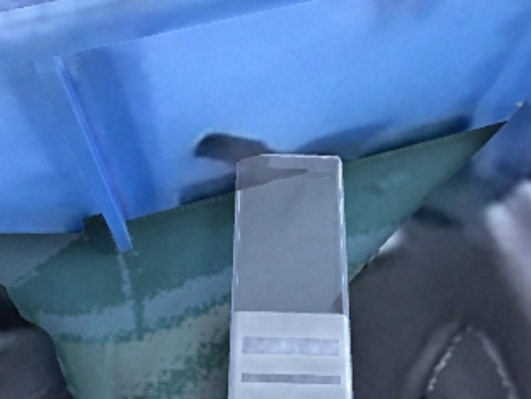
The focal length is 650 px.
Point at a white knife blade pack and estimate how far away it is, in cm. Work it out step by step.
Location: (298, 295)
Opposite edges: (229, 350), (350, 350)
Size in pixels = 350 - 229 = 121 px
Physical size: about 2.2 cm
Depth = focal length * physical size / size in pixels = 650 * 2.2 / 121 = 11.8 cm
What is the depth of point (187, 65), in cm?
10.0
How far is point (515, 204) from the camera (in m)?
0.136
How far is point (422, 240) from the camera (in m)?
0.136
